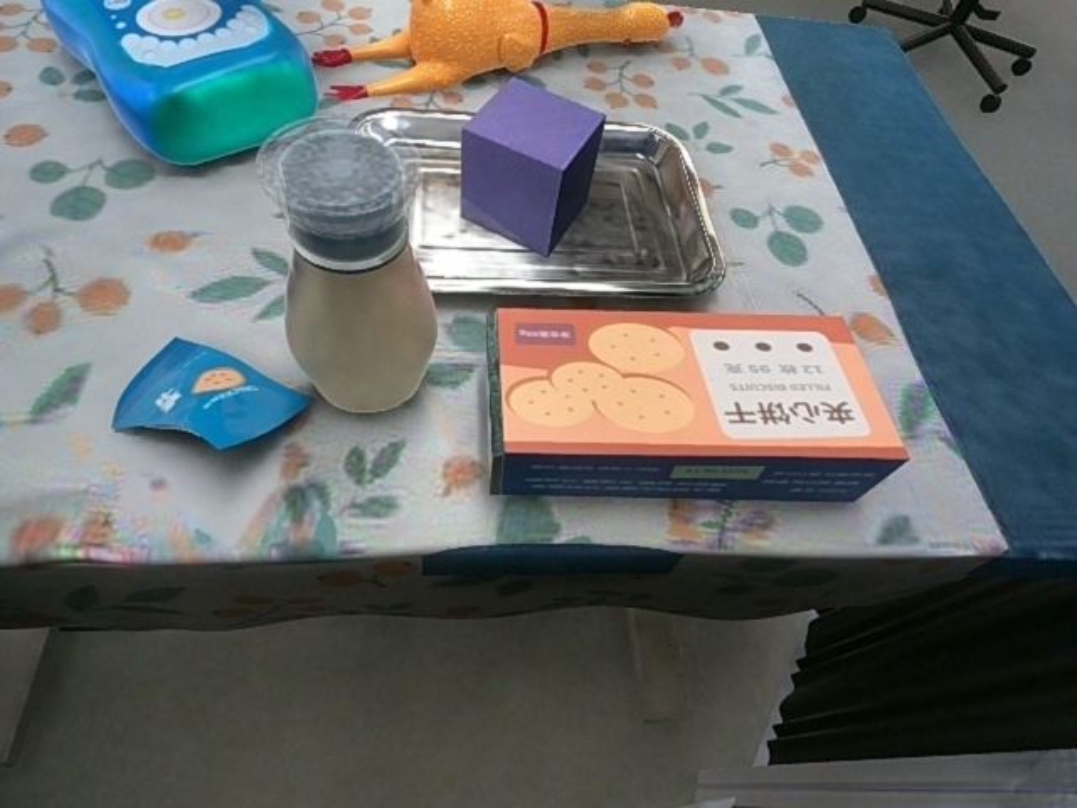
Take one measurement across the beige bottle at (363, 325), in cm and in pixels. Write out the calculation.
Physical size ≈ 6.9 cm
Edge pixels: (286, 331), (437, 320)
Size in the image = sqrt((437 - 286)^2 + (331 - 320)^2) = 151 px
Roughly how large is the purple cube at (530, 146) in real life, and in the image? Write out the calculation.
Physical size ≈ 9.5 cm
Edge pixels: (495, 233), (553, 93)
Size in the image = sqrt((553 - 495)^2 + (233 - 93)^2) = 152 px
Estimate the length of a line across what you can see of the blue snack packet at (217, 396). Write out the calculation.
Physical size ≈ 9.3 cm
Edge pixels: (131, 380), (299, 412)
Size in the image = sqrt((299 - 131)^2 + (412 - 380)^2) = 171 px
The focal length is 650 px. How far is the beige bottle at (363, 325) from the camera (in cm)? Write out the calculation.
Depth = focal length * physical size / size in the image = 650 * 6.9 / 151 = 29.7 cm
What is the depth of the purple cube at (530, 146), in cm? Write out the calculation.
Depth = focal length * physical size / size in the image = 650 * 9.5 / 152 = 40.6 cm
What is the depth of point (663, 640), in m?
0.99
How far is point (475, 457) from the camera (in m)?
0.35
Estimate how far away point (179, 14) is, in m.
0.43
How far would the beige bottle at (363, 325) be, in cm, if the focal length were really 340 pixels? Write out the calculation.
Depth = focal length * physical size / size in the image = 340 * 6.9 / 151 = 15.5 cm
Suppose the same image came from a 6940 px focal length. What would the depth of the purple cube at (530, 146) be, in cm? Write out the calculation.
Depth = focal length * physical size / size in the image = 6940 * 9.5 / 152 = 433.8 cm
